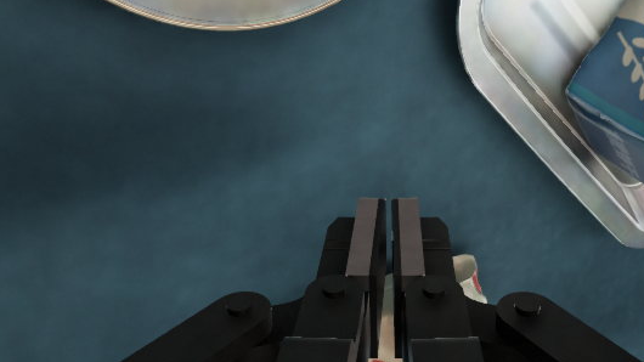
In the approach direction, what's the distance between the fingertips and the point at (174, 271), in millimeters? Around 37 mm
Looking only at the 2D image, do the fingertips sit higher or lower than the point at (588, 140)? Lower
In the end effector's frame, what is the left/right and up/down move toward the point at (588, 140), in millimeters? Right: 80 mm; down: 28 mm
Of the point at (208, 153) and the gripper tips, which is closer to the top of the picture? The point at (208, 153)
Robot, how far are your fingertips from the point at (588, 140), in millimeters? Around 150 mm
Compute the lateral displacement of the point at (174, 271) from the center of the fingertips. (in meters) Left: 0.068 m
